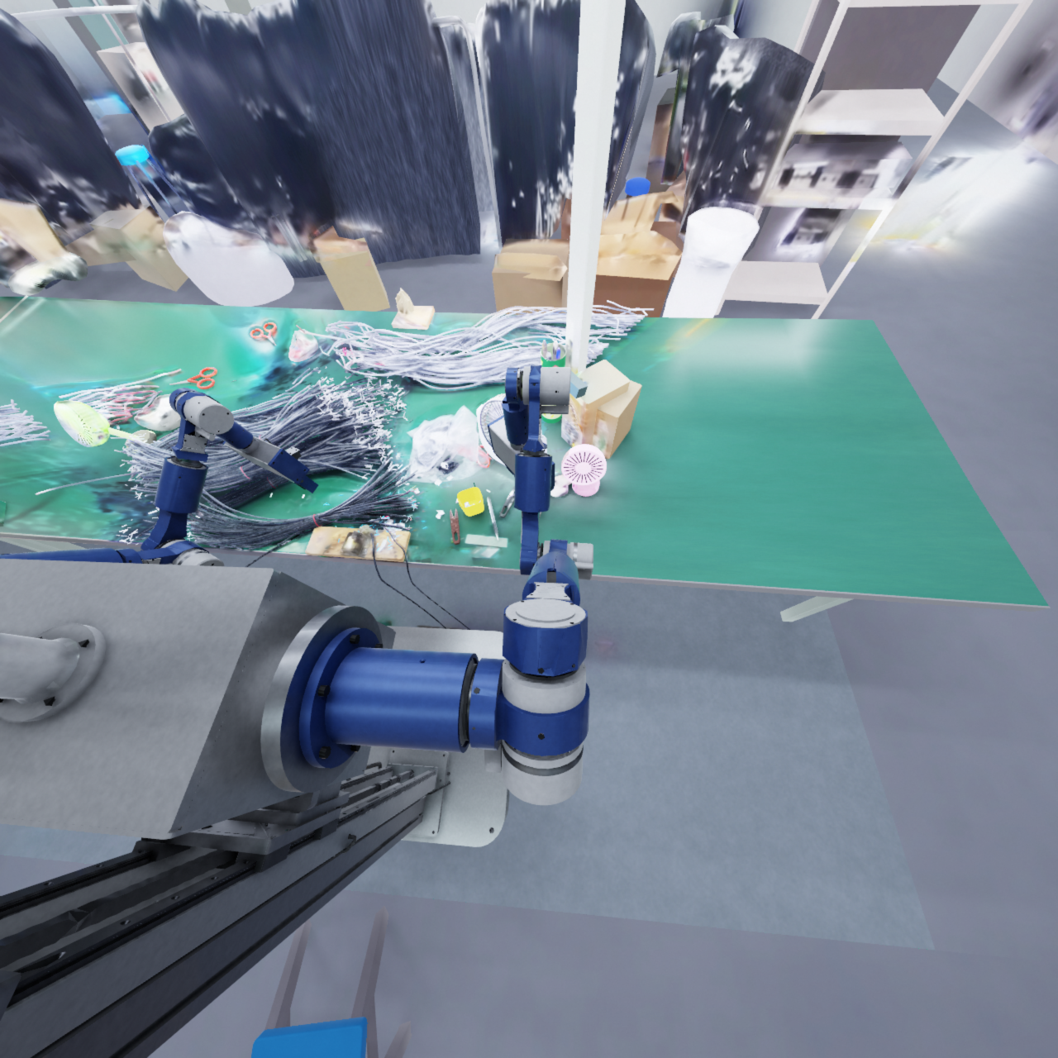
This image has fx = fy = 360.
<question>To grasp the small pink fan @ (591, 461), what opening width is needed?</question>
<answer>109 millimeters, roughly.</answer>
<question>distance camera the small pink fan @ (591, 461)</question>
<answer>852 millimeters, roughly.</answer>
